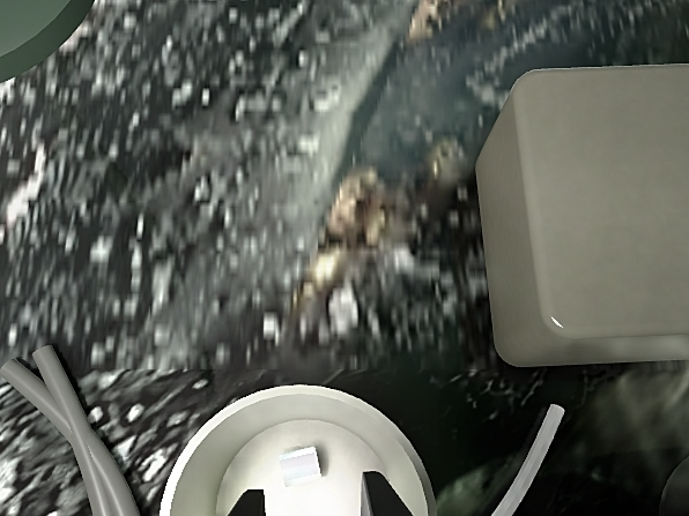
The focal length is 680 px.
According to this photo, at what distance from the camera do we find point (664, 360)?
21.5 cm

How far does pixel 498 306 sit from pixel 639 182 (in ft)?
0.176

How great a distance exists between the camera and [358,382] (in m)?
0.210

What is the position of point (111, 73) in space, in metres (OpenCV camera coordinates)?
(-0.082, -0.065, 0.240)

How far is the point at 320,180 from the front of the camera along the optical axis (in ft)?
0.755

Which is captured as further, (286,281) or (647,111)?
(286,281)

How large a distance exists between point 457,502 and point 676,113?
0.125 meters

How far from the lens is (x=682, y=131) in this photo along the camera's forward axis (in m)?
0.182

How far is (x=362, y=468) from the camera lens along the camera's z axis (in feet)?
0.657

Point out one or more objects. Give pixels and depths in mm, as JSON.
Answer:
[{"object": "grey box", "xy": [601, 195], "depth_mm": 176}, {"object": "crossed grey rods", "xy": [110, 508], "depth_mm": 189}]

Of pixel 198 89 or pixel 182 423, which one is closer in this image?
pixel 182 423

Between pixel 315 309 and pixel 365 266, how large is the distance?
0.072 ft

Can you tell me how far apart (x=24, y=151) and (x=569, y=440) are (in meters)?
0.200

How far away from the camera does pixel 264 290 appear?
0.716 feet

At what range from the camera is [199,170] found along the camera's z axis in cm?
23.0

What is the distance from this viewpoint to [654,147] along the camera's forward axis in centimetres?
18.1

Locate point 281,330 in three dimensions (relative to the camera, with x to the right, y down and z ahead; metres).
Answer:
(-0.020, 0.023, 0.215)

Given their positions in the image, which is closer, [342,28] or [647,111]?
[647,111]
